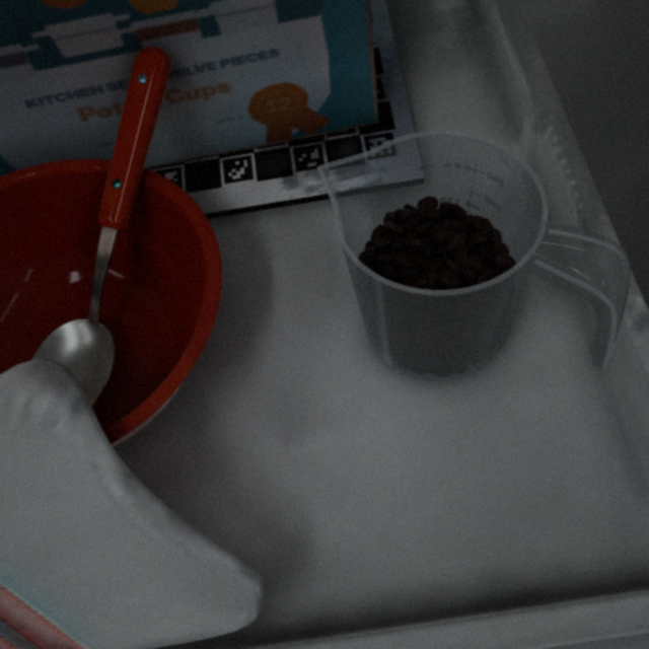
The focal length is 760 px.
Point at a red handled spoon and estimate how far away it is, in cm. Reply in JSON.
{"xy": [137, 129], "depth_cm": 35.2}
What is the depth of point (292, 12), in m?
0.354
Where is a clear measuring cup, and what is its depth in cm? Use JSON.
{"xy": [501, 178], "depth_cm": 32.2}
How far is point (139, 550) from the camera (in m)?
0.267
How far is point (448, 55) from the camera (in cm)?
46.6
